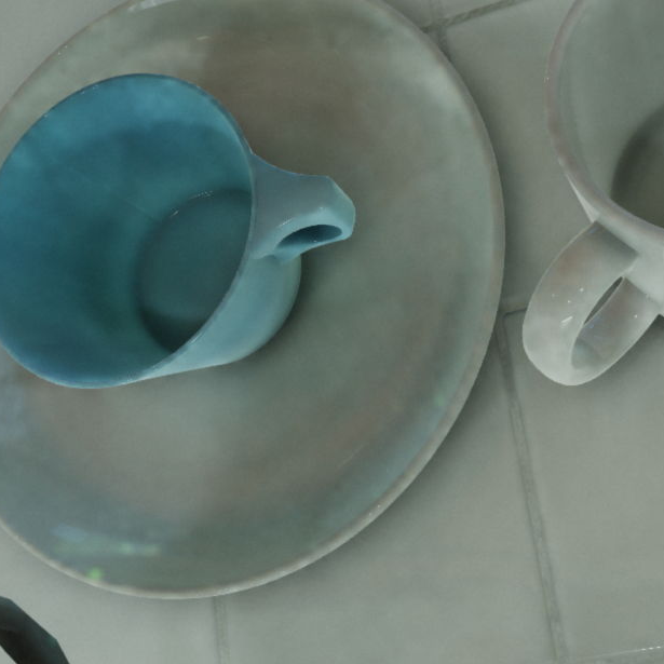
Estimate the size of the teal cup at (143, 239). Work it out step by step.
Physical span ~ 9.6 cm
Opposite edges: (28, 370), (240, 130)
Span in pixels = sqrt((240 - 28)**2 + (370 - 130)**2) = 320 px
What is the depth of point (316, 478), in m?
0.322
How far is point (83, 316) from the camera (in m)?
0.332
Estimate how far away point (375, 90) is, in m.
0.351
